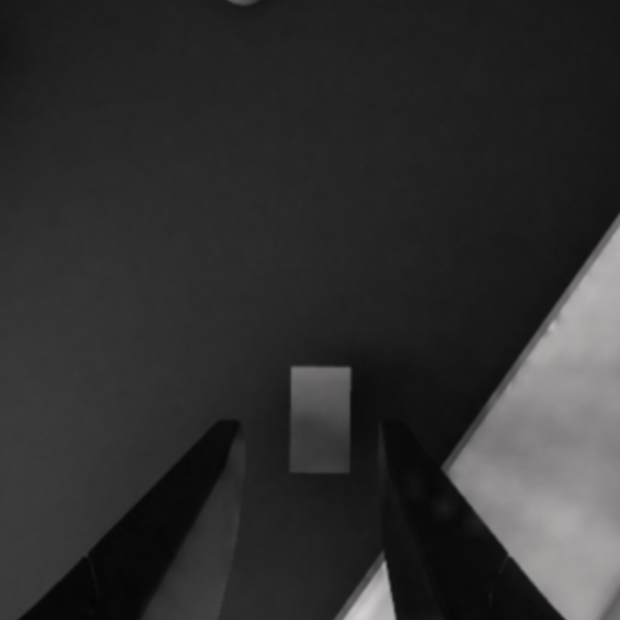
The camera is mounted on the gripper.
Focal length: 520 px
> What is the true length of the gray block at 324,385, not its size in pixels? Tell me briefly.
Approximately 2.1 cm.
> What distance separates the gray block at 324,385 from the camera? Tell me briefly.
10.4 cm, roughly.
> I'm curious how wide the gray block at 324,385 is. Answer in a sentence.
It measures about 1.2 cm.
